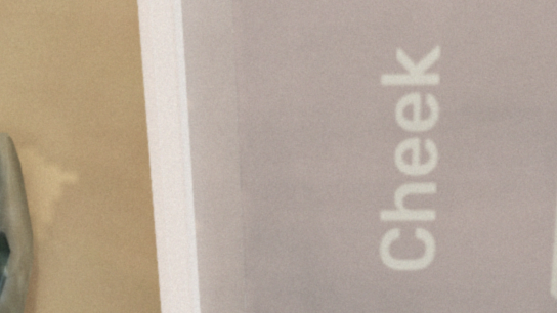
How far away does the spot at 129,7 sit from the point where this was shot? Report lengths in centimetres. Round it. ~8 cm
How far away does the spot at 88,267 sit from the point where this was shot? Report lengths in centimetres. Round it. ~9 cm
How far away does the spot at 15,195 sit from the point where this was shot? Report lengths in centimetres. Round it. ~8 cm
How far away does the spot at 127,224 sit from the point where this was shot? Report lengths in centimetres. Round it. ~9 cm
